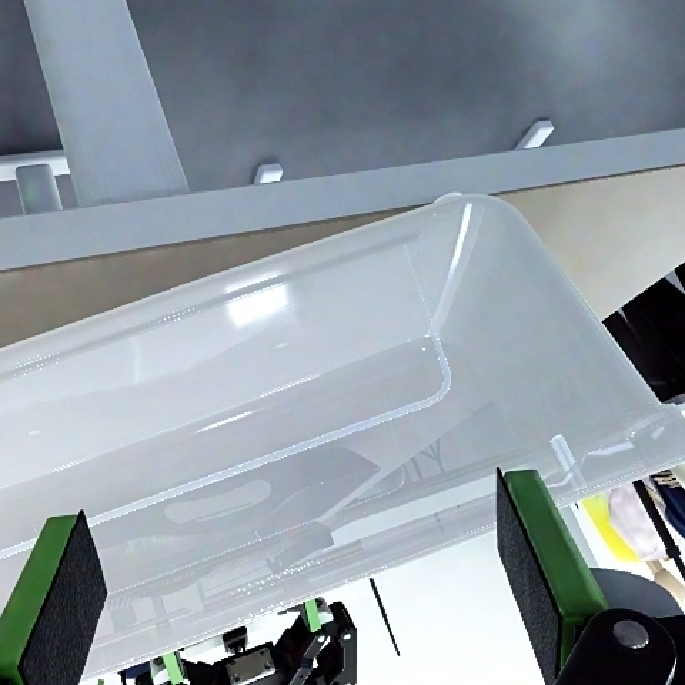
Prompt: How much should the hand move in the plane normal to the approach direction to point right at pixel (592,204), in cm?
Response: 12.5 cm right / 2.3 cm up

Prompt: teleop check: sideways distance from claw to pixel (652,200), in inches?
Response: 6.3 in right

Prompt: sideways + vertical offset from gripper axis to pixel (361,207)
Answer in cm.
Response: 2.3 cm right / 3.7 cm up

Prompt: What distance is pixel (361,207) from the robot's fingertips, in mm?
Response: around 113 mm

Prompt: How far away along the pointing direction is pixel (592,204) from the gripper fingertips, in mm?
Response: around 160 mm

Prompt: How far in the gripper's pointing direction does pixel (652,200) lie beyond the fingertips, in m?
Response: around 0.180 m

